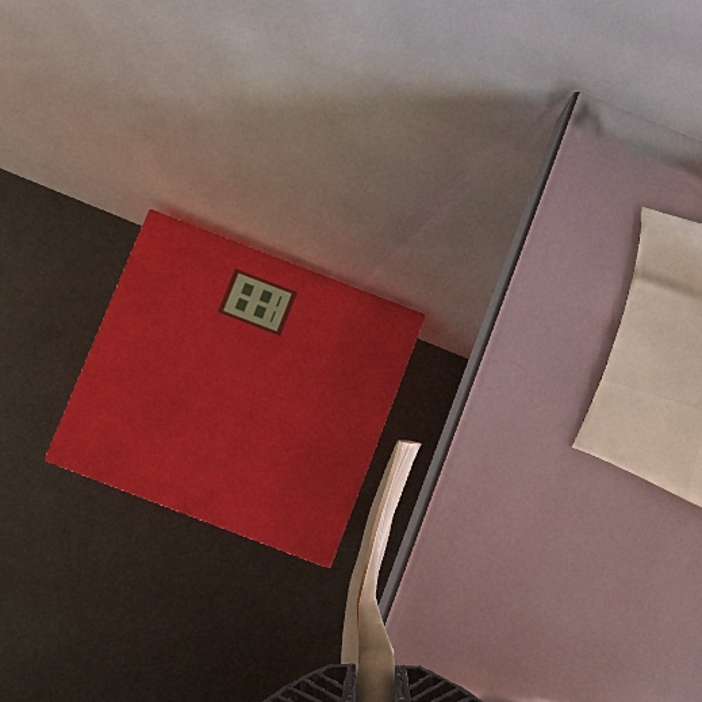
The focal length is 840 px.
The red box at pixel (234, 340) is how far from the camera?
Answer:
about 87 centimetres
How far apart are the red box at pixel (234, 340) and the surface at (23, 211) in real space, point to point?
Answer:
about 39 centimetres
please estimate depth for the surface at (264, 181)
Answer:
about 66 centimetres
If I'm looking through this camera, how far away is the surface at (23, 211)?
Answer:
about 107 centimetres
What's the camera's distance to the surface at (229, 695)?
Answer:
about 102 centimetres
